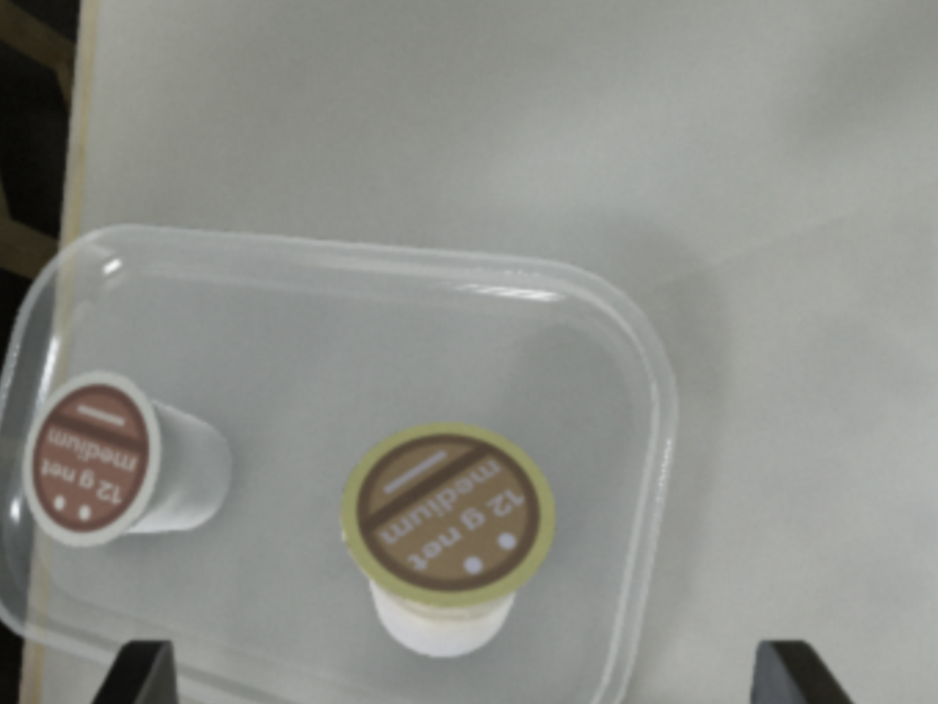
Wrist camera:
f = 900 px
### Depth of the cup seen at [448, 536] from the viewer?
20.5 centimeters

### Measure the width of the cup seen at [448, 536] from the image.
4.8 centimeters

